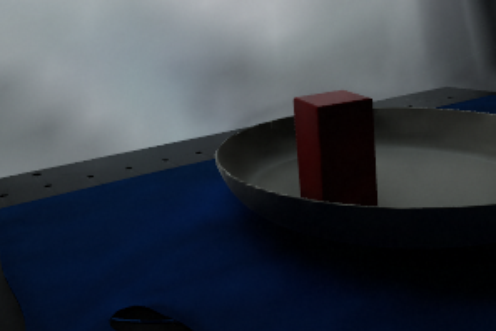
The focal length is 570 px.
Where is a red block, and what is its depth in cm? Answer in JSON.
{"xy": [346, 179], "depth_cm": 27.0}
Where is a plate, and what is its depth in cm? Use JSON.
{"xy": [438, 194], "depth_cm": 30.0}
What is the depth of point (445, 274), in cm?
22.4
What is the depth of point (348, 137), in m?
0.267
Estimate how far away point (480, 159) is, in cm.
35.5
